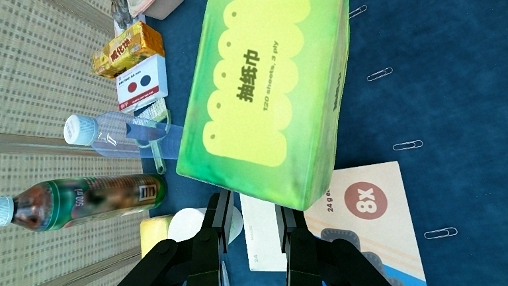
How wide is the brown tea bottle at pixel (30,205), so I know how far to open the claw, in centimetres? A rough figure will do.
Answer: 6
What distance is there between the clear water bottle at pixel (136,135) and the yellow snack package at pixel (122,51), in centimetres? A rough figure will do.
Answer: 27
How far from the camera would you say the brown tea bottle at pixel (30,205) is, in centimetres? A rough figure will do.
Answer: 22
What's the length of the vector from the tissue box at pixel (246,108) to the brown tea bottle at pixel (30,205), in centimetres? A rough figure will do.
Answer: 28
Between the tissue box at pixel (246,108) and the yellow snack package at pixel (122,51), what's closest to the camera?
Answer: tissue box
